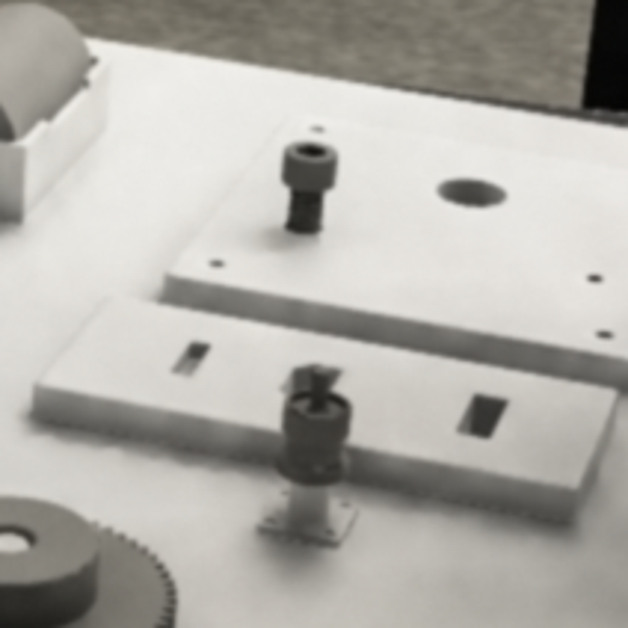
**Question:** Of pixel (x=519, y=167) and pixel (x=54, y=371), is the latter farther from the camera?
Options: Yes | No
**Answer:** No

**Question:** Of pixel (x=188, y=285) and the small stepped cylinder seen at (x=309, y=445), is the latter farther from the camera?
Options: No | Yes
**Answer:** No

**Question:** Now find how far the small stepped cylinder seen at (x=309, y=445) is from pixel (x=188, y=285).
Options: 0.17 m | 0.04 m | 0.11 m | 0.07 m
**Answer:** 0.11 m

